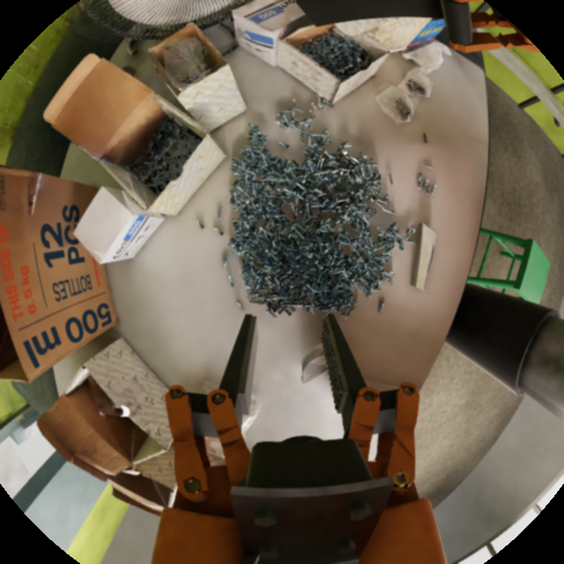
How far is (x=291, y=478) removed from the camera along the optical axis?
0.107 ft

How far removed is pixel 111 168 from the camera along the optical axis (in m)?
0.251

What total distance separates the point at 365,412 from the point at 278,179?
12.30 inches

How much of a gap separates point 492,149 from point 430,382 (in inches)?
67.05

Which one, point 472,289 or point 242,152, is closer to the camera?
point 242,152

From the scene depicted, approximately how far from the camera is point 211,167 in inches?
12.56

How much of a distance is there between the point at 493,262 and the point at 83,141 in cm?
195.6

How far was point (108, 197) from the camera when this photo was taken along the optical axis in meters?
0.253

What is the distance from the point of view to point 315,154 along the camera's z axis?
31.7 cm

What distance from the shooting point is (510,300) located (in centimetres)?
28.7

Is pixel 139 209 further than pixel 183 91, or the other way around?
pixel 139 209

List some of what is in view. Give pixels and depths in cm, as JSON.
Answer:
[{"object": "white box", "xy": [117, 230], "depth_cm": 26.2}, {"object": "green stool", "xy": [534, 260], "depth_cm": 69.6}, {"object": "cream rectangular bar", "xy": [424, 250], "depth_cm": 33.3}, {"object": "desk fan", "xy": [204, 26], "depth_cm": 22.9}, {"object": "open cardboard box", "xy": [118, 119], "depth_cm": 22.3}]

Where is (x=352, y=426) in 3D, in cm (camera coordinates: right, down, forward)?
(2.6, 5.3, 7.4)

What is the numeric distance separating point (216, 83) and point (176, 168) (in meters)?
0.146

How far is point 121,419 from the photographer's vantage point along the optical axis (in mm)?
357

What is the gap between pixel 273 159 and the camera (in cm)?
31.7

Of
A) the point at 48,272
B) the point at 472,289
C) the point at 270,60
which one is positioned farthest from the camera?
the point at 472,289

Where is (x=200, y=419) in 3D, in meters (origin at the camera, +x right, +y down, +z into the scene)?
(-0.035, 0.059, 0.086)
